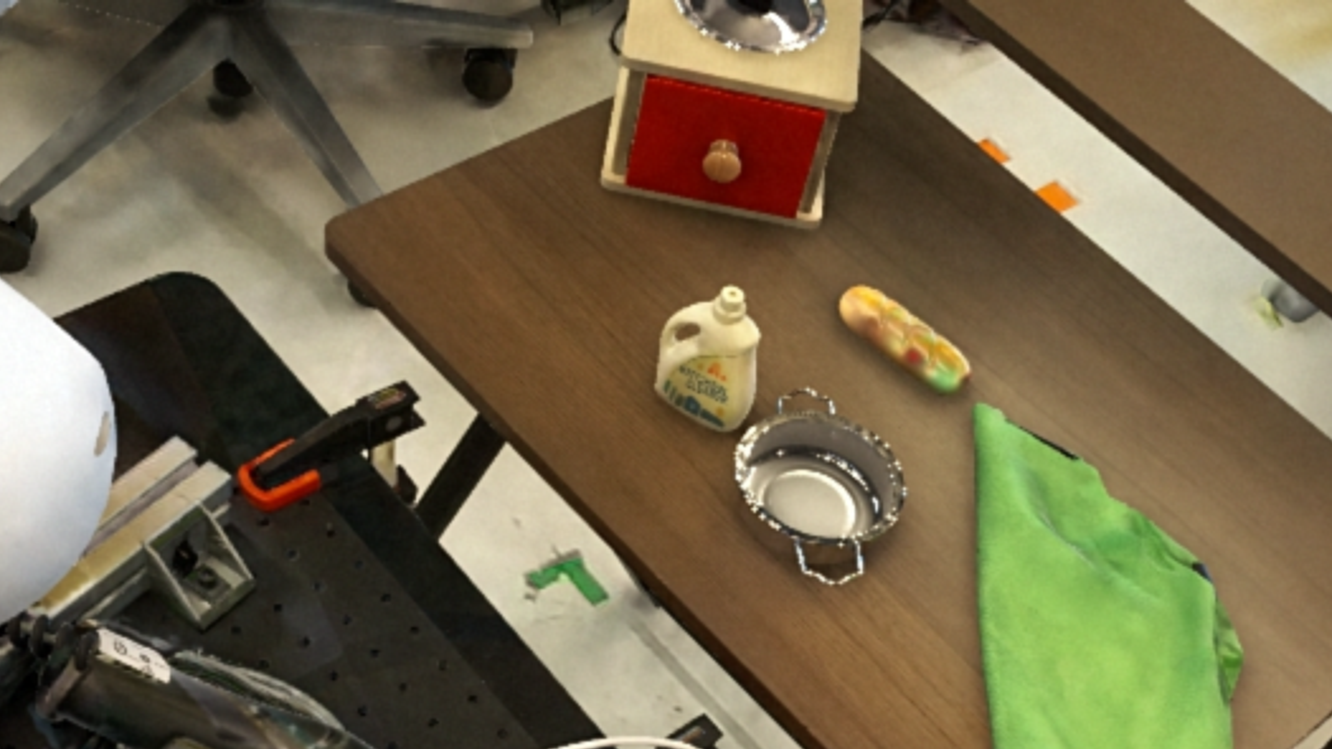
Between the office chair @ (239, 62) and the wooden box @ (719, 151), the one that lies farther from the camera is the office chair.
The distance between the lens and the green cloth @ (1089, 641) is 1083 mm.
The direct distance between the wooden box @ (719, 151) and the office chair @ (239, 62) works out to 1115 mm.
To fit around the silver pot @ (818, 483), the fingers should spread 99 mm.
